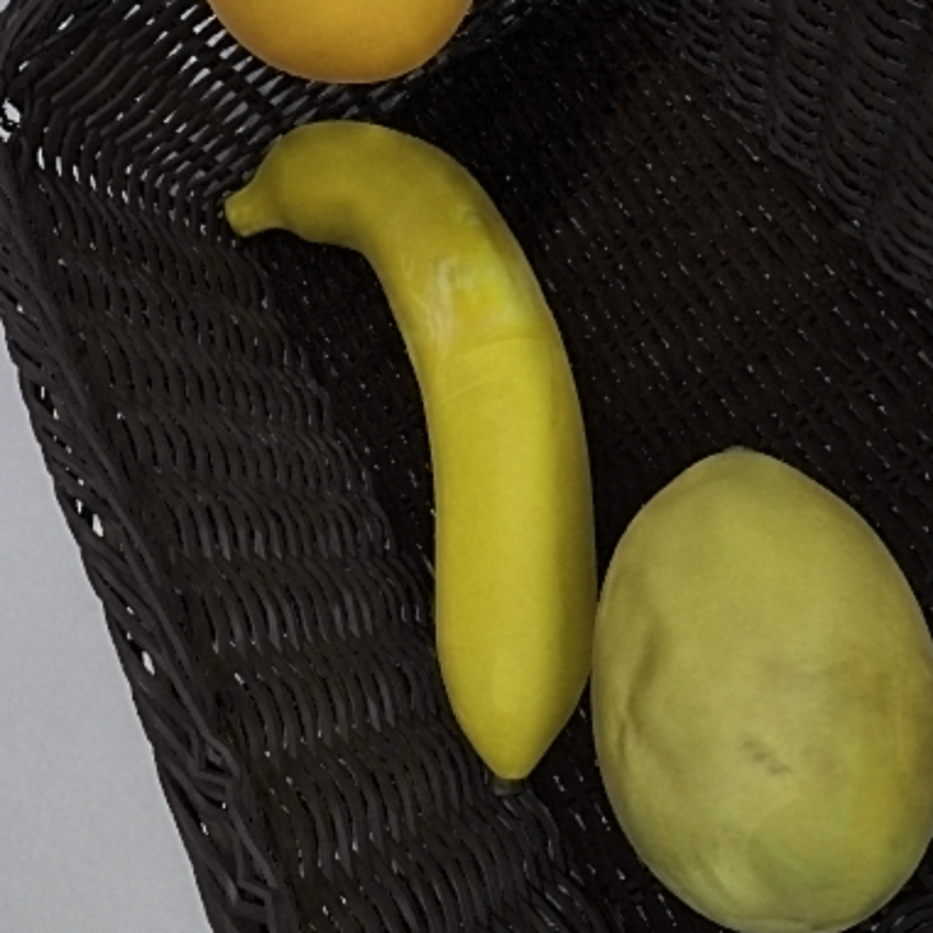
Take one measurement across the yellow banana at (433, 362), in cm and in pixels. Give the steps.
Real size ≈ 15.5 cm
Opposite edges: (324, 122), (583, 688)
Apparent size = sqrt((583 - 324)^2 + (688 - 122)^2) = 622 px
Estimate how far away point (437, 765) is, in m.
0.218
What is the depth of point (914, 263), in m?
0.236
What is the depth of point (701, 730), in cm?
17.1
